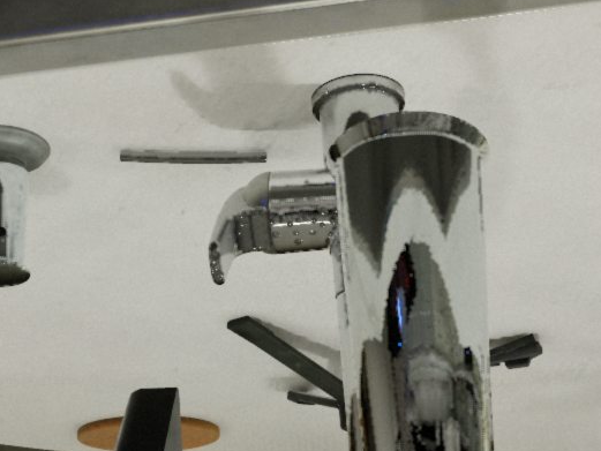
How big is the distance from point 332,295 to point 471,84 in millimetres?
338

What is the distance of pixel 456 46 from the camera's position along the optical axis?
50.2 cm

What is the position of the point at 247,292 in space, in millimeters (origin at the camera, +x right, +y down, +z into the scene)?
(-44, 55, 822)

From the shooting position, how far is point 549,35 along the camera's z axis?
0.50 m

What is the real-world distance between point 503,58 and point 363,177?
0.26m

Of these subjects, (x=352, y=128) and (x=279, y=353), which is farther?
(x=279, y=353)

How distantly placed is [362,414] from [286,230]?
0.813 feet

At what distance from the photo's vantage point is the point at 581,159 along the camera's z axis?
0.63 metres

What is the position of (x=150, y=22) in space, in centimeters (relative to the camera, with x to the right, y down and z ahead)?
(-7.6, -10.3, 50.4)

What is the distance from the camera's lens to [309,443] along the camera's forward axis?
4.638 ft

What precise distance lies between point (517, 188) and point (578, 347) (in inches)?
16.25

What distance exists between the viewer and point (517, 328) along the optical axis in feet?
3.11

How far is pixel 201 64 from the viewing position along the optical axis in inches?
19.86

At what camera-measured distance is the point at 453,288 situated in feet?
0.86

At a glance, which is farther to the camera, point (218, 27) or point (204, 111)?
point (204, 111)

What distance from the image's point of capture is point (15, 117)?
544mm

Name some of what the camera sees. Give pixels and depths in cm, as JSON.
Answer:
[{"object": "faucet lever handle", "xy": [253, 215], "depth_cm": 50.0}, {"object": "black tripod", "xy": [317, 378], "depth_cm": 94.9}, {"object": "slender metal rod", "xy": [185, 157], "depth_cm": 58.8}]

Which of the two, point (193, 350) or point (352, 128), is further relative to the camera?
point (193, 350)
